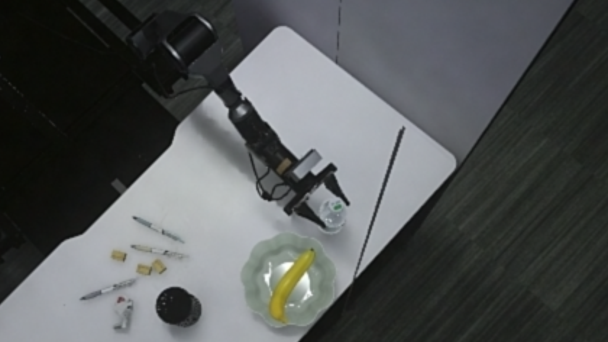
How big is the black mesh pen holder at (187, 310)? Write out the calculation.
Real span ≈ 11.3 cm
Opposite edges: (157, 297), (199, 318)
Span in pixels = √((199 − 157)² + (318 − 297)²) = 47 px
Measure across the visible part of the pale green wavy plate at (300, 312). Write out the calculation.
Real span ≈ 21.8 cm
Opposite edges: (254, 313), (322, 245)
Span in pixels = √((322 − 254)² + (313 − 245)²) = 96 px
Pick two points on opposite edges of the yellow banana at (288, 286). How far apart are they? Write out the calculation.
Real span ≈ 16.4 cm
Opposite edges: (275, 319), (302, 253)
Span in pixels = √((302 − 275)² + (319 − 253)²) = 71 px
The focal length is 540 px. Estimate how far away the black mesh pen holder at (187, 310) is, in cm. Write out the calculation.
Depth = focal length × real span ÷ span in pixels = 540 × 11.3 ÷ 47 = 129.8 cm
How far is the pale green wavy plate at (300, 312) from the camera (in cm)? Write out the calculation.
Depth = focal length × real span ÷ span in pixels = 540 × 21.8 ÷ 96 = 122.6 cm
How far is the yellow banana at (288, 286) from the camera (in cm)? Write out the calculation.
Depth = focal length × real span ÷ span in pixels = 540 × 16.4 ÷ 71 = 124.7 cm
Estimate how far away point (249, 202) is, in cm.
133.7
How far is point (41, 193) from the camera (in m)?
1.42
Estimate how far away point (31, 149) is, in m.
1.42
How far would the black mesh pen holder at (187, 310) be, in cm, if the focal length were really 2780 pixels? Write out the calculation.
Depth = focal length × real span ÷ span in pixels = 2780 × 11.3 ÷ 47 = 668.4 cm
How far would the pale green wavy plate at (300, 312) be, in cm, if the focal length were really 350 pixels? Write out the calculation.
Depth = focal length × real span ÷ span in pixels = 350 × 21.8 ÷ 96 = 79.5 cm
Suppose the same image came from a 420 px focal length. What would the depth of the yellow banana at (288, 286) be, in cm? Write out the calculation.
Depth = focal length × real span ÷ span in pixels = 420 × 16.4 ÷ 71 = 97.0 cm
